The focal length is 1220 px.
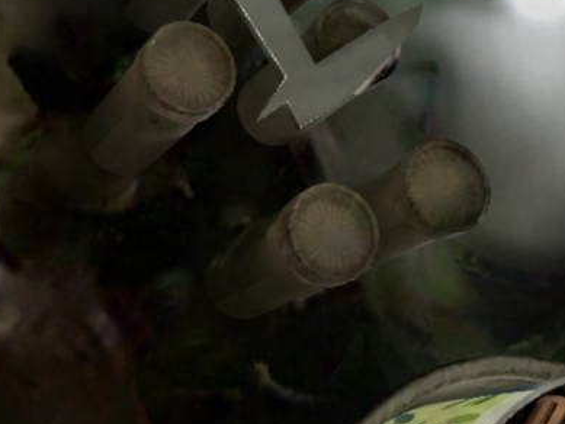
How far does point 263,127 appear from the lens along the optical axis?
0.582 metres

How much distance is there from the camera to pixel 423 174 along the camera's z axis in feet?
1.665

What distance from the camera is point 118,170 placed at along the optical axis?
0.557 metres

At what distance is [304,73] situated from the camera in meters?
0.491

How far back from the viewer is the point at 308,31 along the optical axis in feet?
1.713

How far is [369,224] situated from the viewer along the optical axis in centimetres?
49.6

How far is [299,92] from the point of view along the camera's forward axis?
0.488 meters

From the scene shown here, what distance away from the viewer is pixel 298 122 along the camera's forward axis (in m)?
0.485
